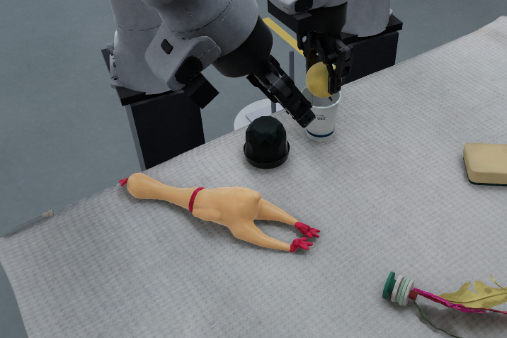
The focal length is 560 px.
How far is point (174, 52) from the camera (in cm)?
56.7
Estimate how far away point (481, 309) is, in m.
0.74
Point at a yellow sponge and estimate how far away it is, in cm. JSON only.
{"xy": [505, 159], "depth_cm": 94.2}
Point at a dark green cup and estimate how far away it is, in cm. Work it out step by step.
Location: (263, 142)
Opposite edges: (266, 116), (266, 162)
Size in the image = 162 - 116 = 46 px
Actual size: about 8.1 cm
Distance from the camera = focal length * actual size / size in the image = 560 * 8.1 / 46 = 98.6 cm
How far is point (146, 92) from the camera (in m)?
1.14
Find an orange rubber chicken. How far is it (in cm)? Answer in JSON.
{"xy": [227, 209], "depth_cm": 84.7}
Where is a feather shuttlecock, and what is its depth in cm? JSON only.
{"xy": [404, 291], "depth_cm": 74.9}
